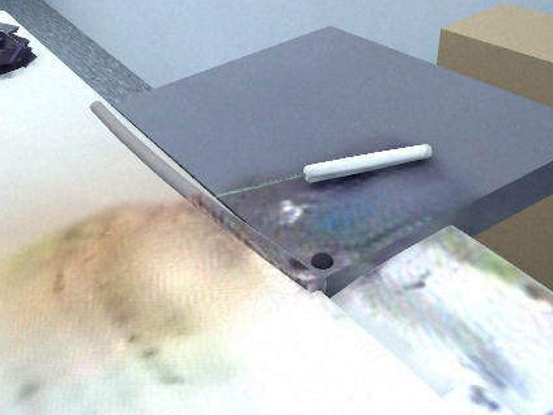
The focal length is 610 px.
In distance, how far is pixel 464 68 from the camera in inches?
37.51

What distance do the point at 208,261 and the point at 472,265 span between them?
0.538ft

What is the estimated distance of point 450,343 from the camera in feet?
1.170

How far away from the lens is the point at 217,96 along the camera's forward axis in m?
0.575

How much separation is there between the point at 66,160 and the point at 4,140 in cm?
8.0

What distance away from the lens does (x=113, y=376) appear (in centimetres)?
32.2

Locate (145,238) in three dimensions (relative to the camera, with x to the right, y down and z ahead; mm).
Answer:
(-89, 21, 408)

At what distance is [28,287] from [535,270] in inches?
33.55

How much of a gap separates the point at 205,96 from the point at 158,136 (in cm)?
8.0

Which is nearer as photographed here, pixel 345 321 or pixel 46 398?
pixel 46 398

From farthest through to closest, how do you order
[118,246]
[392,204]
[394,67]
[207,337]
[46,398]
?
[394,67]
[392,204]
[118,246]
[207,337]
[46,398]

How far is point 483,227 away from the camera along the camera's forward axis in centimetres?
45.7

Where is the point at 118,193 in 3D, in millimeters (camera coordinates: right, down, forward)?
(-120, -11, 452)

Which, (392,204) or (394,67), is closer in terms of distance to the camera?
(392,204)

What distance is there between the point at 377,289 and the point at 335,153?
0.441 feet

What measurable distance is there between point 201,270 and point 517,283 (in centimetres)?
18.8

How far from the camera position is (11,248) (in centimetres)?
40.6

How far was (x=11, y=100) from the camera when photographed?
588 millimetres

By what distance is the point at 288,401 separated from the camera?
309 mm

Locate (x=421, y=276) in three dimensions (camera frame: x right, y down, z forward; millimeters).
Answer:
(88, 42, 395)

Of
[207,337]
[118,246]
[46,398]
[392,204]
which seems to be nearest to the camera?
[46,398]

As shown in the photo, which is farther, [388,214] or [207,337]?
[388,214]

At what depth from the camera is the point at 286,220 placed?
42.3cm
